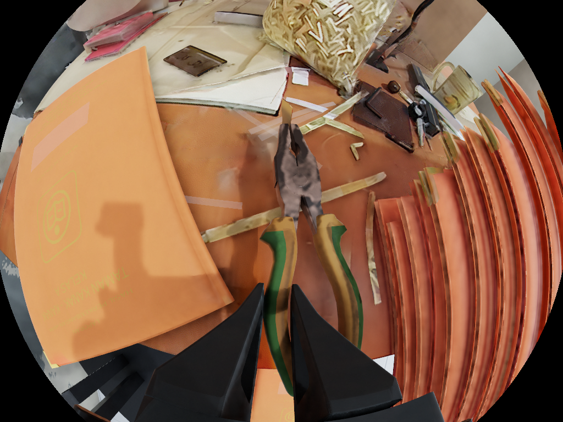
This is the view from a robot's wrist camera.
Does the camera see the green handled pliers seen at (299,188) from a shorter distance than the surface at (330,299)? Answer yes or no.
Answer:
Yes
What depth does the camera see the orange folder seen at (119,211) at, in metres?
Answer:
Around 0.111 metres.
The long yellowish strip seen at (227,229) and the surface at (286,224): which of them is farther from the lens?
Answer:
That's the long yellowish strip seen at (227,229).
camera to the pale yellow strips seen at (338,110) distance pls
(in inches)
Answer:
That's 7.5 inches.
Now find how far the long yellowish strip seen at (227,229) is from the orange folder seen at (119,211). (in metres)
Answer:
Looks like 0.086 metres.
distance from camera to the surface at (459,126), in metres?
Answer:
Maybe 0.230 metres.
